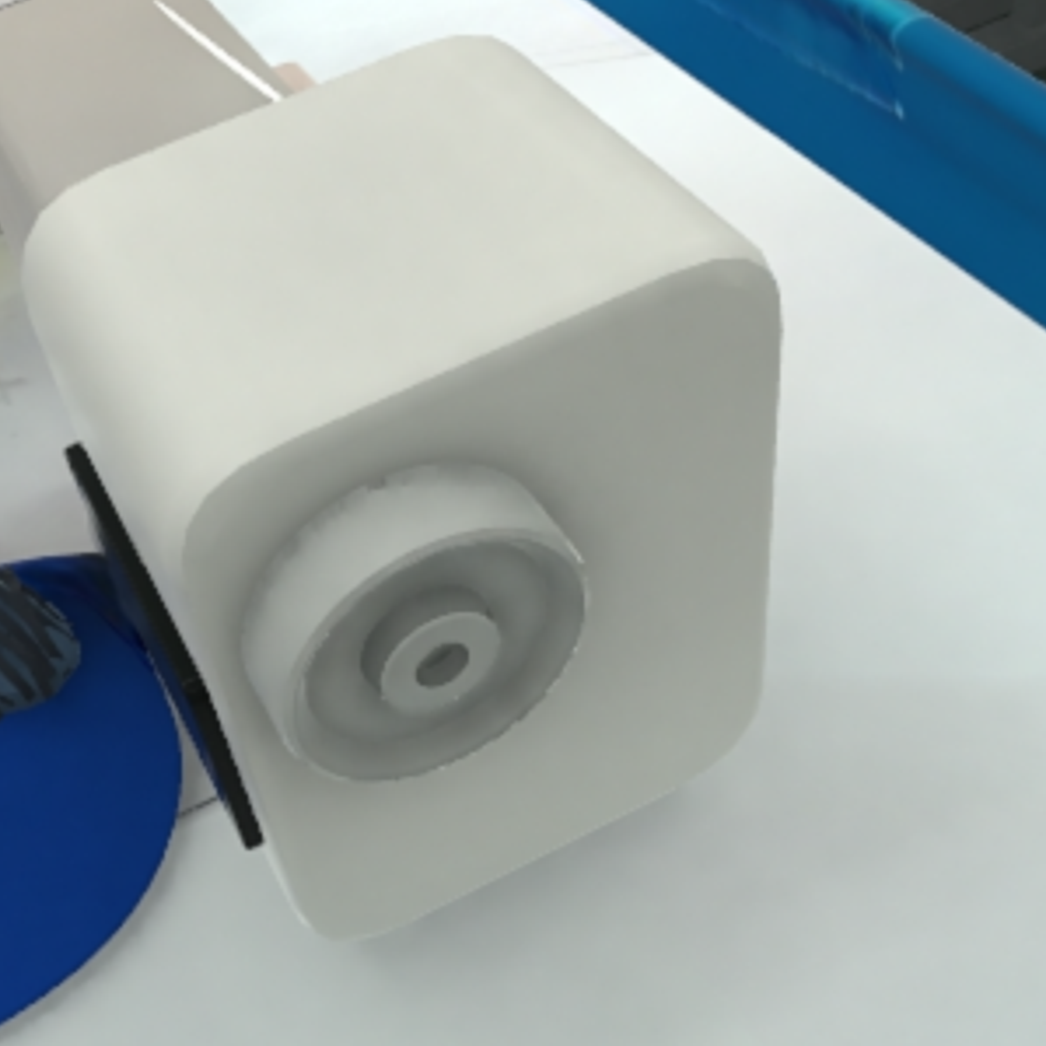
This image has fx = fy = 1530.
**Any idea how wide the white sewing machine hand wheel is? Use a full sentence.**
The width across the white sewing machine hand wheel works out to 7.8 cm.

